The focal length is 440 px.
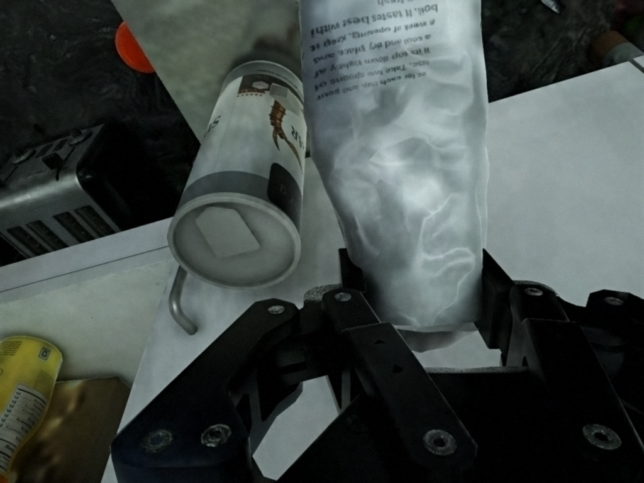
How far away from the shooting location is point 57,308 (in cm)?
47.0

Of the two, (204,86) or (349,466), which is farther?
(204,86)

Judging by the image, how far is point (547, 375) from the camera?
8.3 centimetres

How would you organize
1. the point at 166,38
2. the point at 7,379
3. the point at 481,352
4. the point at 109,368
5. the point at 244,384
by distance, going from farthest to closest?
the point at 109,368, the point at 7,379, the point at 166,38, the point at 481,352, the point at 244,384

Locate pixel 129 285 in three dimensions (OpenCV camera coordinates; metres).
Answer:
(-0.194, 0.044, 0.443)

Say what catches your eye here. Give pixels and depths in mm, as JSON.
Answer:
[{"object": "sugar container", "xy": [250, 181], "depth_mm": 246}]

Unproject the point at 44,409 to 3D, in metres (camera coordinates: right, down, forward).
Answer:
(-0.305, 0.185, 0.482)

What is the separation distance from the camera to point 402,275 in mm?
141

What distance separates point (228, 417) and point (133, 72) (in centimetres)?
88.8

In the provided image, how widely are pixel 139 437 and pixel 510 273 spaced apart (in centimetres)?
22.8

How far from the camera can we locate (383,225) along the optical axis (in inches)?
5.79

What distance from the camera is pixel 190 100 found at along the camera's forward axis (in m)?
0.39

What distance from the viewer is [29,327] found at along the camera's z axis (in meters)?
0.50

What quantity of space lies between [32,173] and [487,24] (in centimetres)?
87.0

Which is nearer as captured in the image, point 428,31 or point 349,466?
point 349,466

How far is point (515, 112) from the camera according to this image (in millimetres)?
357

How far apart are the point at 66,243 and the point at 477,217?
3.030 feet

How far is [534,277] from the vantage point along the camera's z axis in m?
0.25
